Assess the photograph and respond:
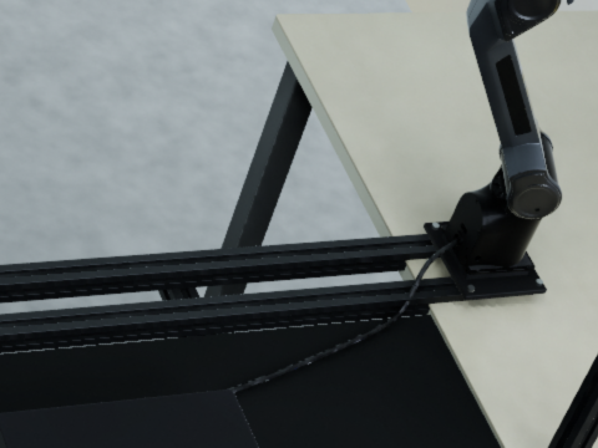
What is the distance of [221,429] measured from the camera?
223.7 centimetres

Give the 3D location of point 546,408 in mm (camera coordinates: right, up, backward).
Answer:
(280, -209, -2486)

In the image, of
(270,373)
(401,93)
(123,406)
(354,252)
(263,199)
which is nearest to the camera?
(123,406)

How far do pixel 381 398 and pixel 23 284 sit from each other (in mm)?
416

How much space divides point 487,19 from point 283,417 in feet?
1.577

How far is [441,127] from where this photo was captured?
2814 mm

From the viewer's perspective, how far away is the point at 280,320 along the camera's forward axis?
2.474m

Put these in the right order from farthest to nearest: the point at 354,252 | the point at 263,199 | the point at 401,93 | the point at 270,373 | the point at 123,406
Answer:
the point at 263,199 > the point at 401,93 > the point at 354,252 > the point at 270,373 > the point at 123,406

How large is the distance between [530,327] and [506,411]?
14.9 centimetres

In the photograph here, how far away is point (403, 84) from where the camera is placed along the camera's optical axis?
9.379 feet

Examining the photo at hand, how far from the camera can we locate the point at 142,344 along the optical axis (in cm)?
239.3

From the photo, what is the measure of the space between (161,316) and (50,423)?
0.848 feet

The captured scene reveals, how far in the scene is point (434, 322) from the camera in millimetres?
2550

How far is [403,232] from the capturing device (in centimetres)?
264.2

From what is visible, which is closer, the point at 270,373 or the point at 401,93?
the point at 270,373

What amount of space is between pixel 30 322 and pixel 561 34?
102.5 cm

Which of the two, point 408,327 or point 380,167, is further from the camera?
point 380,167

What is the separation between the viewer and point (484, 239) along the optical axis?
2.536 m

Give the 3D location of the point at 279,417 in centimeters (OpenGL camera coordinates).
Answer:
(-2.1, -20.9, -237.0)

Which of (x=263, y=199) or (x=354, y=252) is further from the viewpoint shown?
(x=263, y=199)

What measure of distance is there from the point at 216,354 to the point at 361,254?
0.248 metres

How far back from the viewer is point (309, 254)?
2547 millimetres

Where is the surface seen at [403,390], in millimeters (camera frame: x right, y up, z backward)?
(116, -186, -2454)
